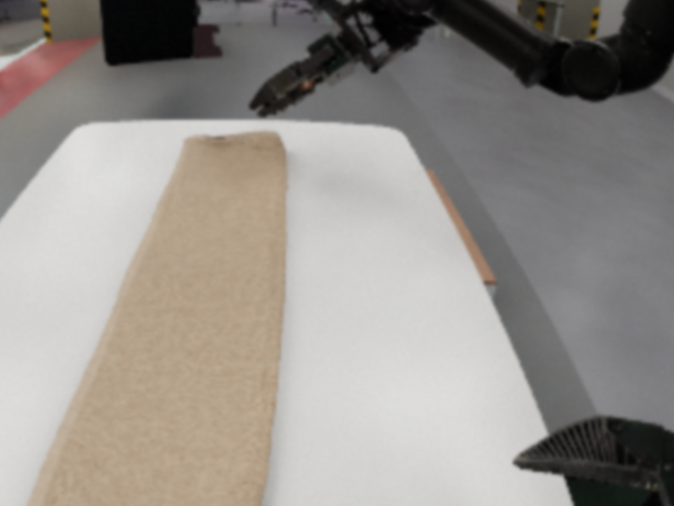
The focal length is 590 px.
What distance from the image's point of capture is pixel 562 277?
7.437 ft

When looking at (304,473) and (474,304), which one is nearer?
(304,473)

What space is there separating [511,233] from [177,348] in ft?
7.33

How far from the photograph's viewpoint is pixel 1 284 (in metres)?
0.57

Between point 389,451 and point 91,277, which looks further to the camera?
point 91,277

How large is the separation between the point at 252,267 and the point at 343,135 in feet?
1.58

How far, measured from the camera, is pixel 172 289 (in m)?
0.56

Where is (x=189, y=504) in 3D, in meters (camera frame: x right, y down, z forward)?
(-0.096, 0.165, 0.353)

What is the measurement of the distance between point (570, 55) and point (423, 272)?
0.34 meters

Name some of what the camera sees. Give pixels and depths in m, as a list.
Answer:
- long beige towel (184, 477): 0.373 m

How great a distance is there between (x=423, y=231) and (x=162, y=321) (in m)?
0.36

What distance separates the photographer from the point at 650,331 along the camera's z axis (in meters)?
2.04

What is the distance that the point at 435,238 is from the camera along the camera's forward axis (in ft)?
2.41

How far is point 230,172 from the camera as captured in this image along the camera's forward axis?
32.50 inches

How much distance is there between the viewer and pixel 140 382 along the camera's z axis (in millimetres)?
453

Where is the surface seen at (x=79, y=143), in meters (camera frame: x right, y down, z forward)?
(-0.431, -0.205, 0.940)

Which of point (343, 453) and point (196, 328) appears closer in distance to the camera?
point (343, 453)

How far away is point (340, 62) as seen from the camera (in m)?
0.82
